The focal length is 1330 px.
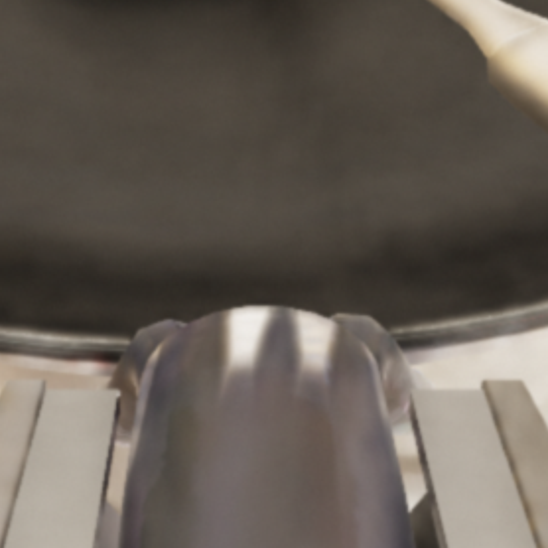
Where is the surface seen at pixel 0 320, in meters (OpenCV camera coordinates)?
(-0.042, 0.007, 0.206)

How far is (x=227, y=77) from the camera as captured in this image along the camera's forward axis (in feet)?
0.928

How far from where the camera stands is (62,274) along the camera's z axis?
0.751 ft

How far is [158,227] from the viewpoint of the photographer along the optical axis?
247mm

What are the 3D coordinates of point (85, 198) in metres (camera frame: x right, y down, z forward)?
(-0.036, -0.014, 0.253)

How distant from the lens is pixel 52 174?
10.17 inches

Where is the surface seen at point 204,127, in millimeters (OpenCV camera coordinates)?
(-14, -30, 273)

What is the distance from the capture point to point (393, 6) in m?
0.295

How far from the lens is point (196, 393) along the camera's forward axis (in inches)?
4.76

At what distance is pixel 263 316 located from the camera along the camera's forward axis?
0.417ft

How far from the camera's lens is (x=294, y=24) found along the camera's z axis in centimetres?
29.3

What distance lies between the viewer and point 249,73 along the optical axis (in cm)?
28.4
